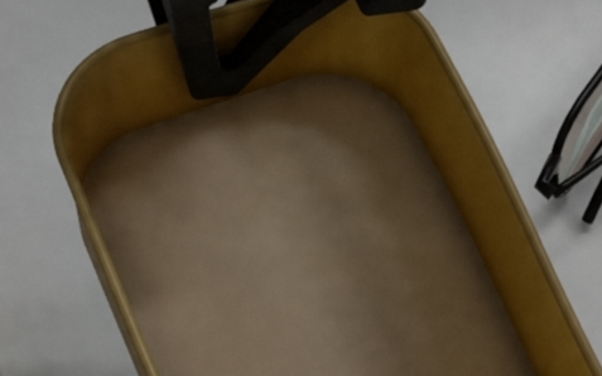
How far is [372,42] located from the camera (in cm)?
70.1

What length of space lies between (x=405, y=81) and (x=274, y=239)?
0.060m

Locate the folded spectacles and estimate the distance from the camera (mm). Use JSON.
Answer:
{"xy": [567, 163], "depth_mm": 797}

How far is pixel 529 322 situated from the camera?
2.200 ft

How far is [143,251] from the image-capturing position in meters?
0.687

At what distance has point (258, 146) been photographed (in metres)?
0.705

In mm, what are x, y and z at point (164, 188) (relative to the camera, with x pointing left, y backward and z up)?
(39, -697, 0)

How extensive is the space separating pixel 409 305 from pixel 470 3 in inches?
7.43

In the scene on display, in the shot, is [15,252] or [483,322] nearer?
[483,322]

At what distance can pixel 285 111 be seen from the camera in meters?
0.711

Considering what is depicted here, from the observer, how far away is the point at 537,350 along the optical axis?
2.202 ft

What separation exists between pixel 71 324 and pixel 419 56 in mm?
162

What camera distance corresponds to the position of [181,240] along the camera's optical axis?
27.15 inches

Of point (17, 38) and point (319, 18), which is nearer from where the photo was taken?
point (319, 18)

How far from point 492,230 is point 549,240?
0.130 metres

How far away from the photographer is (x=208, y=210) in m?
0.695

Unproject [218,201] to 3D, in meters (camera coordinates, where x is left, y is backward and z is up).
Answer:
(0.023, -0.696, -0.004)
